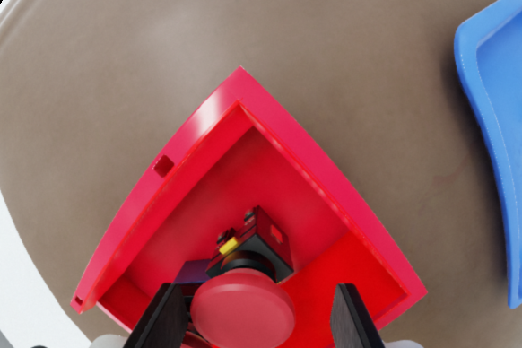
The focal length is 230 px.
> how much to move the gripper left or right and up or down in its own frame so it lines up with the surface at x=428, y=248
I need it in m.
0.136 m to the right, 0.026 m down
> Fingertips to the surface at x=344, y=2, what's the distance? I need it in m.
0.178 m
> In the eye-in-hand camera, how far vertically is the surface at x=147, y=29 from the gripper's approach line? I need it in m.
0.138 m up
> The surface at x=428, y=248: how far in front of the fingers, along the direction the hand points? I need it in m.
0.074 m
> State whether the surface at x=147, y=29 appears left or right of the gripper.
left
